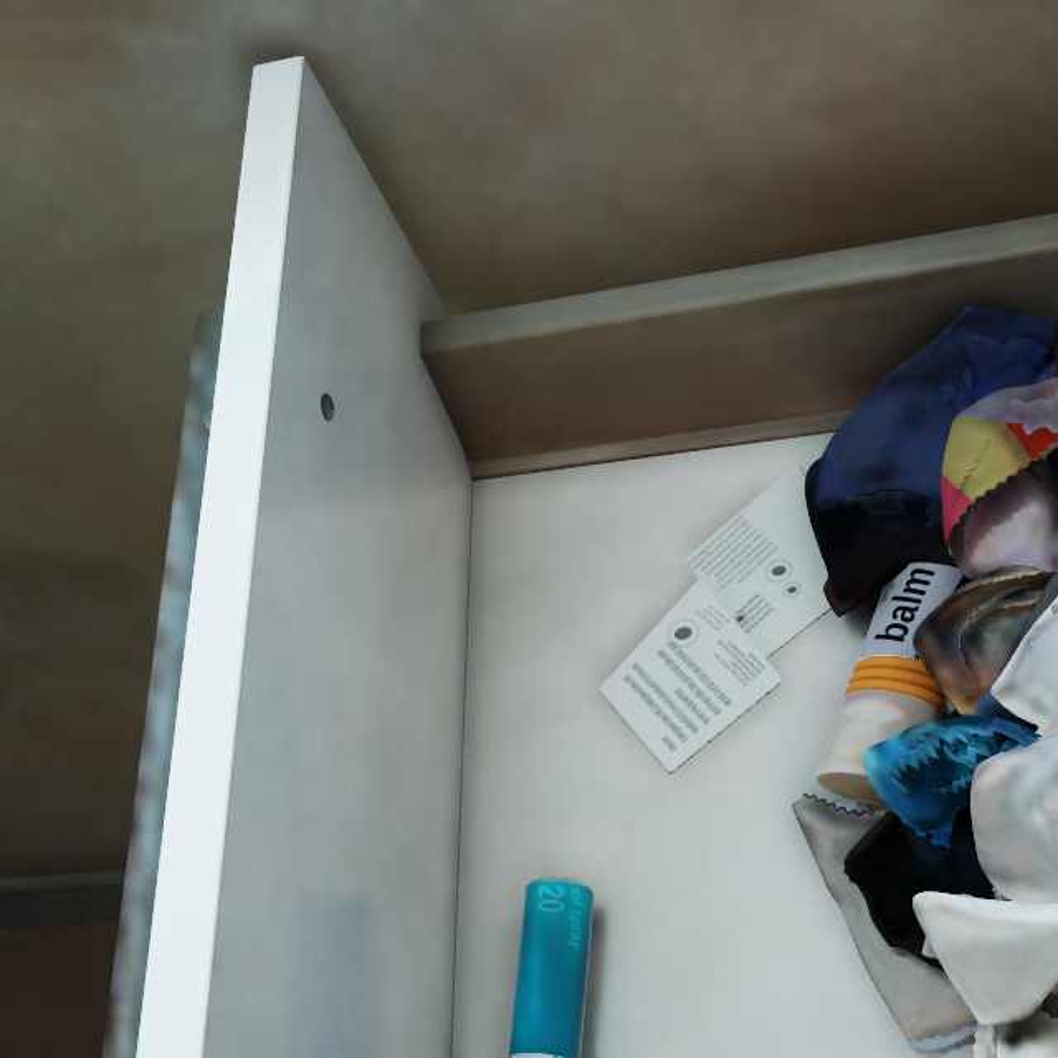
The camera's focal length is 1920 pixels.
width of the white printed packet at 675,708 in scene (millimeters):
54
